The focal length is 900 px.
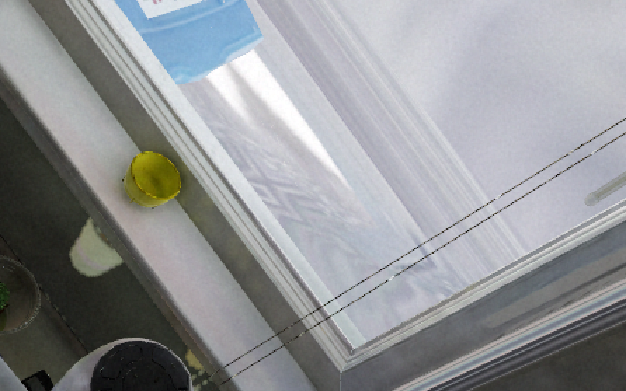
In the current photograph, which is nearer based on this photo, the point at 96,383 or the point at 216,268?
the point at 96,383

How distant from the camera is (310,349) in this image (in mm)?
988

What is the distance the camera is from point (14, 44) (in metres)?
0.986

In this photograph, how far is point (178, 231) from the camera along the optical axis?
39.27 inches

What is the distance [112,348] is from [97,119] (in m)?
0.467

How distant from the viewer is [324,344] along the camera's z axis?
97.9 centimetres

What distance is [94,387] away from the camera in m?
0.568

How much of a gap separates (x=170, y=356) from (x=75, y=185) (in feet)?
1.537

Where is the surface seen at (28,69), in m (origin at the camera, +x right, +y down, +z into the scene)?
(-0.301, -0.134, 0.981)

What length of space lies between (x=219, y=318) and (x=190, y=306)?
3.7cm

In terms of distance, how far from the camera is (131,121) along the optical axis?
100.9 cm

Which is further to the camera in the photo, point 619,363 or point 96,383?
point 619,363

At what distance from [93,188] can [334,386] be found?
13.19 inches

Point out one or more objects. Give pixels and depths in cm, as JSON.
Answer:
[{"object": "yellow cup", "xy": [142, 170], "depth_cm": 99.9}]

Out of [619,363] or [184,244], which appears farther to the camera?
[184,244]

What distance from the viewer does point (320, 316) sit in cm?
98.9

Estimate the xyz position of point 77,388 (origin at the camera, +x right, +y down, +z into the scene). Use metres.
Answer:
(-0.149, 0.123, 0.579)

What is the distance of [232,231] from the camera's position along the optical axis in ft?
3.235
